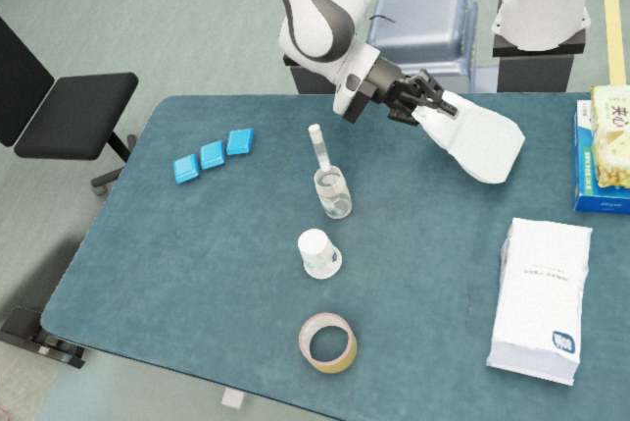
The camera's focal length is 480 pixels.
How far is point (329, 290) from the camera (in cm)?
91.0
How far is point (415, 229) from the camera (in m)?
0.92
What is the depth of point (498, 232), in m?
0.86
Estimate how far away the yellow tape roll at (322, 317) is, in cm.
78.7
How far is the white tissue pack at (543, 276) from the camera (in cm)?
70.6
